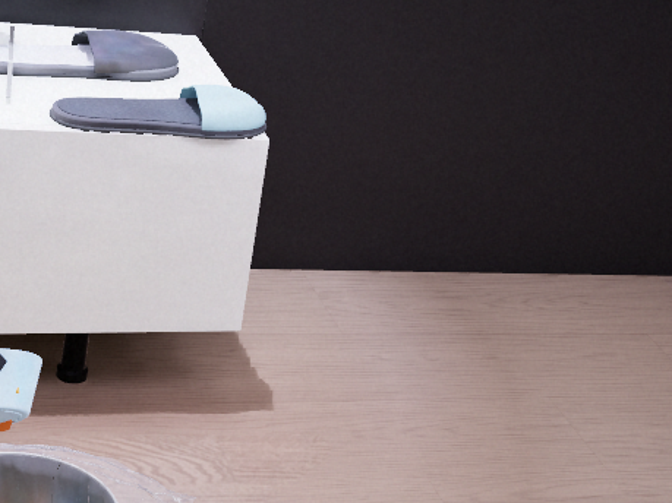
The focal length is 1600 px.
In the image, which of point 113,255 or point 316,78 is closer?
point 113,255

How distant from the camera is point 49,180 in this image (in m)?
2.027

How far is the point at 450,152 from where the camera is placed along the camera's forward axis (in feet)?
8.786

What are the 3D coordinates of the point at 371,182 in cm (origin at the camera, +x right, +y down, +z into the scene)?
(5.8, -11.5, 265.5)

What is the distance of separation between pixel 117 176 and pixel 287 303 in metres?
0.583

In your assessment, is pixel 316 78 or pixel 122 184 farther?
pixel 316 78

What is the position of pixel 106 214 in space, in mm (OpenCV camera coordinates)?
(-296, -48, 2076)

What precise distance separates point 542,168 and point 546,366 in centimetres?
38.6

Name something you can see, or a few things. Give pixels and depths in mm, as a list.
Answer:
- grey slipper (94, 53): 2176 mm
- blue-strapped slipper (173, 119): 2064 mm

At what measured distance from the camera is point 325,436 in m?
2.232

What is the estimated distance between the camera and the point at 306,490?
210.3 cm

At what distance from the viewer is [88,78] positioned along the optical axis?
2.181m

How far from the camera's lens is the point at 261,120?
211.1cm

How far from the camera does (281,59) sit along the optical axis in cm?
249.8

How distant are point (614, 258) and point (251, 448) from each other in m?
0.988

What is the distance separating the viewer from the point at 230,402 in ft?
7.434

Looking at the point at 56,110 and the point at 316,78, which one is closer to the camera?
the point at 56,110

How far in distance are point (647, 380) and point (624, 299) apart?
294mm
